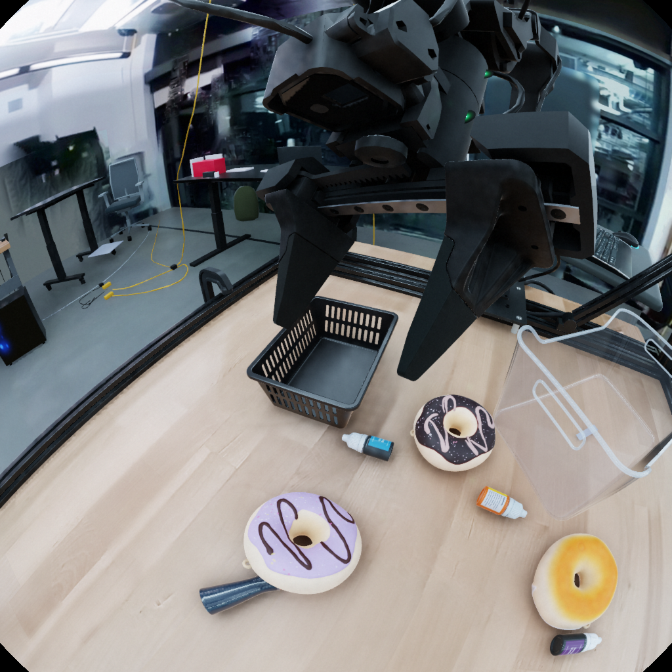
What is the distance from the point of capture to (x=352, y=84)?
9.0 centimetres

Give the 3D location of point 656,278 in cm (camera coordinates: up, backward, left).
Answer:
(8.1, -27.0, -45.1)

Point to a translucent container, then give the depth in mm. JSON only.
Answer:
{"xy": [573, 447], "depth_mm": 178}

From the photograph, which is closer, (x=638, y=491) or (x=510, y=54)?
(x=510, y=54)

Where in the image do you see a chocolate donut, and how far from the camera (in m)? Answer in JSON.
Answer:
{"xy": [459, 417], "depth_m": 0.276}

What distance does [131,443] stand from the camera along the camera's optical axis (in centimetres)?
26.7

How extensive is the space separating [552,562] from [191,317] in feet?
1.64

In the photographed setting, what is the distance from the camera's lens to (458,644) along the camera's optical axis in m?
0.13

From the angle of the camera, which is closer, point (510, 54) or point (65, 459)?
point (510, 54)

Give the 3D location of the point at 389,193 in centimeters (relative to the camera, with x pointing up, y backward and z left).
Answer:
(6.8, -13.7, -2.5)

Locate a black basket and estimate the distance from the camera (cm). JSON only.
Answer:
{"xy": [350, 371], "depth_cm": 36.0}

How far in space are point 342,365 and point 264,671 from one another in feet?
1.04

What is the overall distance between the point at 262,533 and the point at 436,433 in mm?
164

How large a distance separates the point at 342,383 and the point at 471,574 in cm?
23.4

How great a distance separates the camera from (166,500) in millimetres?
224

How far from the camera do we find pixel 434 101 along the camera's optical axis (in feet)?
0.34

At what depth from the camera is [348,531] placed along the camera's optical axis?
0.18 meters

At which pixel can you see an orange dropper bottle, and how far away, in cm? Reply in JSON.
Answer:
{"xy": [496, 499], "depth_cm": 21.1}

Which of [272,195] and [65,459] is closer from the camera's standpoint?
[272,195]

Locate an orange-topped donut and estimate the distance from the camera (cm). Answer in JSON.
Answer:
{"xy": [581, 557], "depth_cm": 14.5}

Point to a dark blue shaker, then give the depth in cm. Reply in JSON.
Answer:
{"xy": [224, 602], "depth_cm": 14.9}

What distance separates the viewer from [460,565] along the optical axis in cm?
18.5

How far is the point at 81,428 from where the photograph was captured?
0.891ft
